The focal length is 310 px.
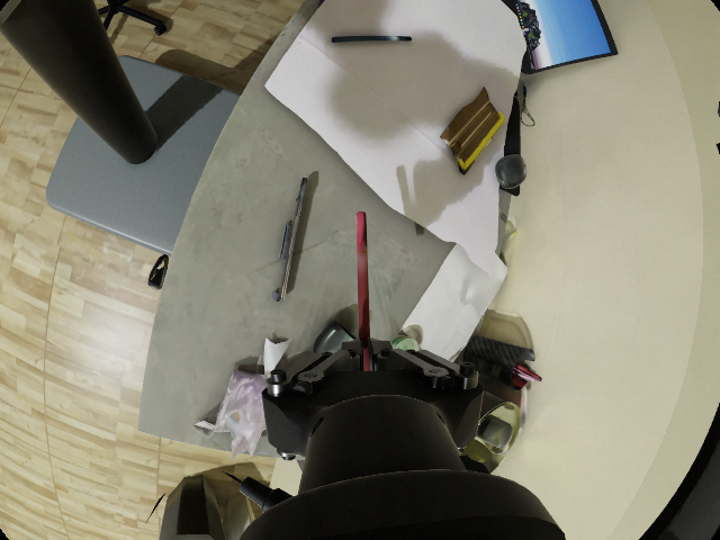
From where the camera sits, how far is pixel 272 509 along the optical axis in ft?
0.129

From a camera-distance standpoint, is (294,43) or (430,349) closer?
(294,43)

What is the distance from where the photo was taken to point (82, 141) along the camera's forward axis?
613 mm

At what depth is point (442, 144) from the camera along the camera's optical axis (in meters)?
0.432

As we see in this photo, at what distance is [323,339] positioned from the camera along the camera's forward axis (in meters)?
0.352

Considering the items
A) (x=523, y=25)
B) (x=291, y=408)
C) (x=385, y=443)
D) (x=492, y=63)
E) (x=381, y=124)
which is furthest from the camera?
(x=523, y=25)

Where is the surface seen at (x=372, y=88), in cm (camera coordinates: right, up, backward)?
(1.8, 25.4, -37.5)

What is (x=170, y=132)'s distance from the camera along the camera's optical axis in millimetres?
746

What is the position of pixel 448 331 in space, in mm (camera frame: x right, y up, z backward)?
(140, -97, -465)

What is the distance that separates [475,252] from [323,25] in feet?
1.347

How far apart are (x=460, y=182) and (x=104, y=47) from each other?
24.33 inches

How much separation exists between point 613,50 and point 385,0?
47.3 cm

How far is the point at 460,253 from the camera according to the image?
1.521 feet

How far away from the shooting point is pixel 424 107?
16.30 inches

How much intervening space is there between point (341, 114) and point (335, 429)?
0.368 m

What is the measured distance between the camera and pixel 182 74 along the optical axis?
0.733 metres

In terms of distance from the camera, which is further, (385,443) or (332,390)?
(332,390)
